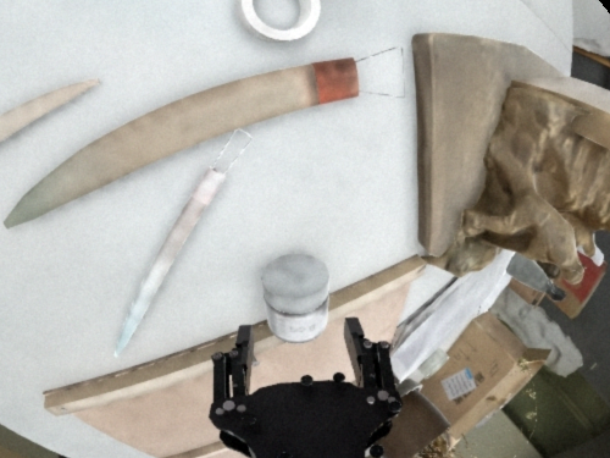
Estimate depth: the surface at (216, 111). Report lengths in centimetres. ~13 centimetres
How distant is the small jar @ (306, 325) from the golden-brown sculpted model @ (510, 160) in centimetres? ~26 centimetres
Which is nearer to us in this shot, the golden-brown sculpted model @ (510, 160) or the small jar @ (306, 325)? the small jar
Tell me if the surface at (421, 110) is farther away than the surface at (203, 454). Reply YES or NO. NO
